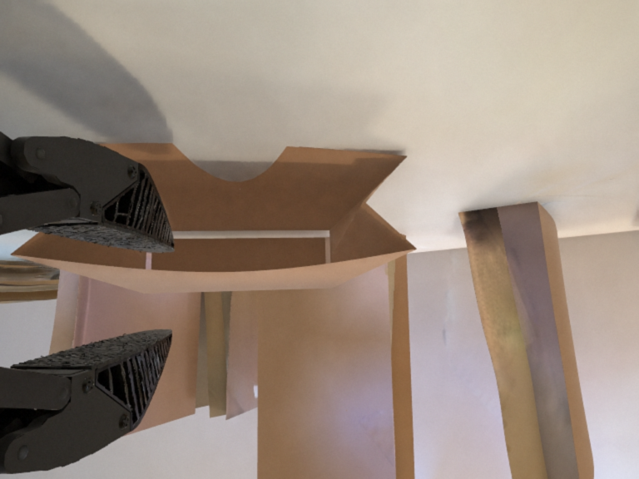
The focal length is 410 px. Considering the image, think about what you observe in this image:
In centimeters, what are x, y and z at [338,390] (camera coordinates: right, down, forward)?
(2.4, 19.1, 52.5)

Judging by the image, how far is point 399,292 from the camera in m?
0.54

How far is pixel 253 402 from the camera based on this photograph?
0.73 m

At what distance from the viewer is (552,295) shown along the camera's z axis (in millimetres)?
380

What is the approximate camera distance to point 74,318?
1.836 feet

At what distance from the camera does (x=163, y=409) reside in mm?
639

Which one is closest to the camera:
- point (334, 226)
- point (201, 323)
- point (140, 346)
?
point (140, 346)

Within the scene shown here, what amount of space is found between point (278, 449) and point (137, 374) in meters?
0.48

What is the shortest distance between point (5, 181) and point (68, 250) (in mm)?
164

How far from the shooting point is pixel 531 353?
39.5 cm

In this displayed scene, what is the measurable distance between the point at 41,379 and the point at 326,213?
31.8 cm

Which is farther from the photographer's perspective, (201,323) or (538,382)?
(201,323)

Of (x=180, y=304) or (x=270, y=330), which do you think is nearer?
(x=270, y=330)

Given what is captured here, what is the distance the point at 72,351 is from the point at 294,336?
0.44 m

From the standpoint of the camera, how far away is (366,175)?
11.17 inches

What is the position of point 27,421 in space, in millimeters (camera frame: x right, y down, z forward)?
(-72, 45, 103)

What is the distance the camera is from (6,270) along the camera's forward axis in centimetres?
71.7
